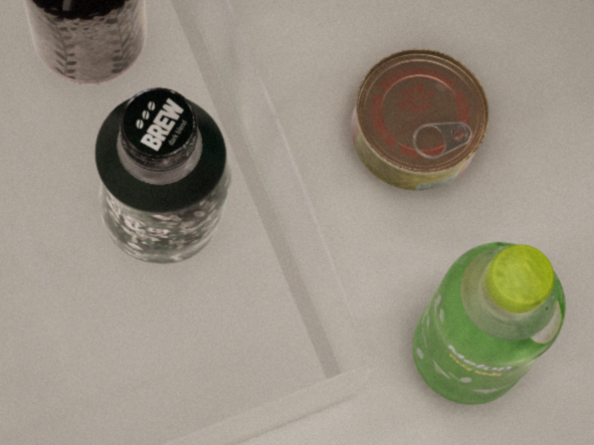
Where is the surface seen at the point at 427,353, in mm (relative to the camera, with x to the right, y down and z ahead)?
(68, 68, 783)

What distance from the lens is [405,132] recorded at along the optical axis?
0.838m

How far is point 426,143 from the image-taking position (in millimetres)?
837

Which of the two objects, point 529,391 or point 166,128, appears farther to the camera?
point 529,391

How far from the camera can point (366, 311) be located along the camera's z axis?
32.83 inches

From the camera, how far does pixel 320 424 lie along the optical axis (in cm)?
81.2

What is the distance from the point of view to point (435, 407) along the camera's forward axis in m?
0.820

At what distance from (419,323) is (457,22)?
198mm

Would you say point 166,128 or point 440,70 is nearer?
point 166,128

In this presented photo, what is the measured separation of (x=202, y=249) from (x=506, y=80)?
0.209 meters

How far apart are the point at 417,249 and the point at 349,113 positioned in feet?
0.297

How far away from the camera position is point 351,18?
0.889 m

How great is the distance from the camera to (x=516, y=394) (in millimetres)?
825

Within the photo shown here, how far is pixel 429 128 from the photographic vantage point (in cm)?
84.0

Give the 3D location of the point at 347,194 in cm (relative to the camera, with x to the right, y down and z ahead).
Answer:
(2.9, -1.6, 85.5)

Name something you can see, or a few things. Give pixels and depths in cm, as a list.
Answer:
- green bottle (475, 365): 73.8 cm
- dark bottle (148, 233): 77.6 cm
- red round can (414, 113): 84.2 cm

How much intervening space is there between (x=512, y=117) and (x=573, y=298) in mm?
113

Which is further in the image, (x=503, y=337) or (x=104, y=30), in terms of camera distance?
(x=104, y=30)
